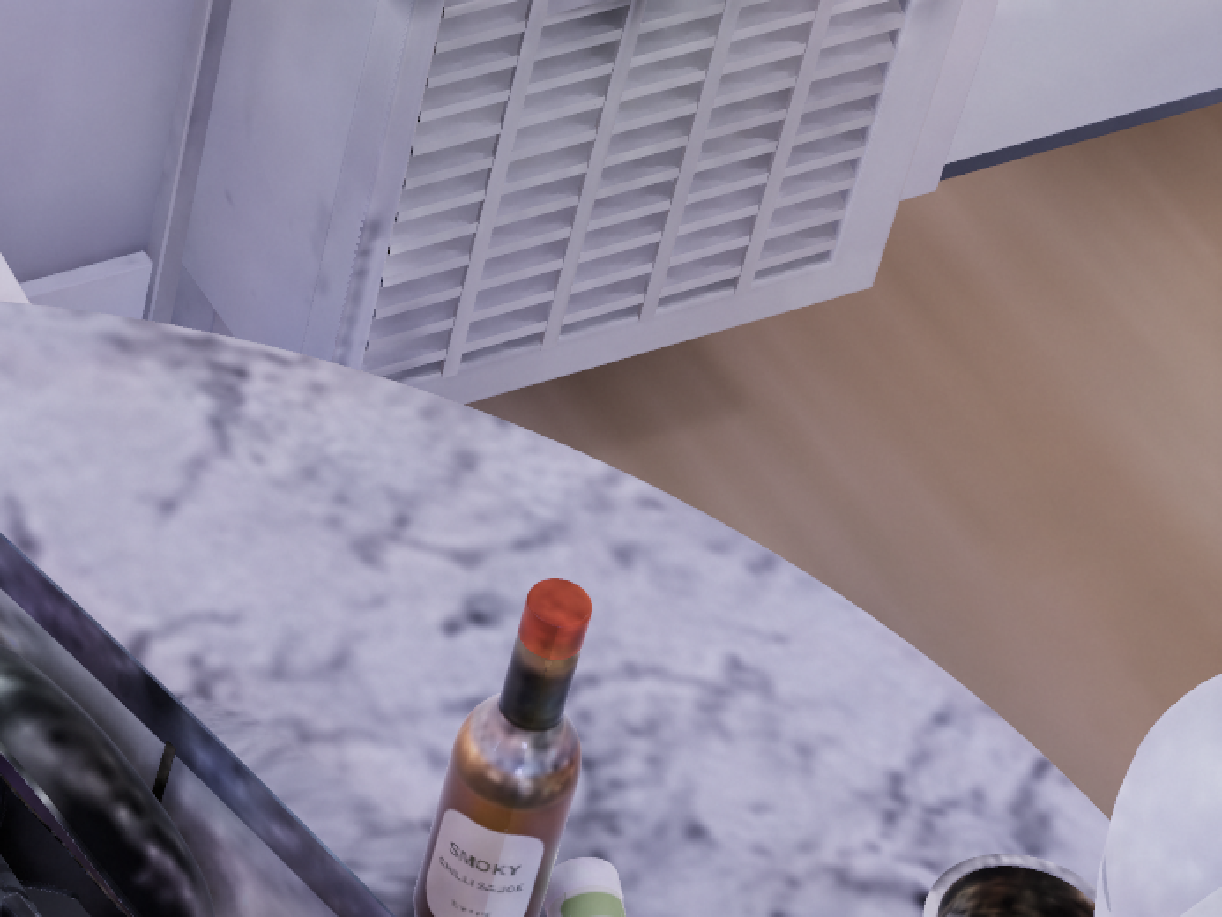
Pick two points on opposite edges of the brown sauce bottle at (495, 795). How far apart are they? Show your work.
True span ≈ 4.8 cm
Edges: (442, 781), (567, 816)
Span in pixels = √((567 − 442)² + (816 − 781)²) = 130 px
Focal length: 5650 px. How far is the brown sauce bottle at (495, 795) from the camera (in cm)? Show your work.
Distance from the camera = focal length × true span ÷ span in pixels = 5650 × 4.8 ÷ 130 = 208.6 cm
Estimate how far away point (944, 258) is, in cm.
357.0
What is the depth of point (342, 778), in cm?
218.7
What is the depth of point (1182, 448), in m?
3.49
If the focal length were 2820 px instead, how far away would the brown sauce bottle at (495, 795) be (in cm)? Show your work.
Distance from the camera = focal length × true span ÷ span in pixels = 2820 × 4.8 ÷ 130 = 104.1 cm
